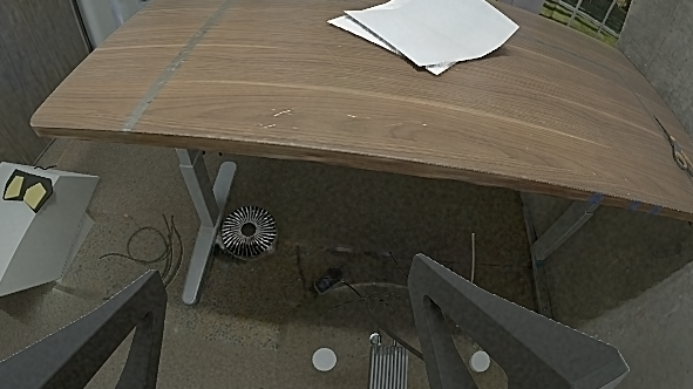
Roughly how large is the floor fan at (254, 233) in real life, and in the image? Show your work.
Physical size ≈ 20.6 cm
Edges: (221, 233), (277, 233)
Apparent size = 277 − 221 = 56 px
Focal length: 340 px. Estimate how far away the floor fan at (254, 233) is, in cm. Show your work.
Depth = focal length × physical size / apparent size = 340 × 20.6 / 56 = 125.1 cm
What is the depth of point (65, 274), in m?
1.14
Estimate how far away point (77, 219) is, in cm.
126.6
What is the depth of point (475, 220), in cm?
132.7
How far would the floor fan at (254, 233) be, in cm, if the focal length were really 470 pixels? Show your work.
Depth = focal length × physical size / apparent size = 470 × 20.6 / 56 = 172.9 cm
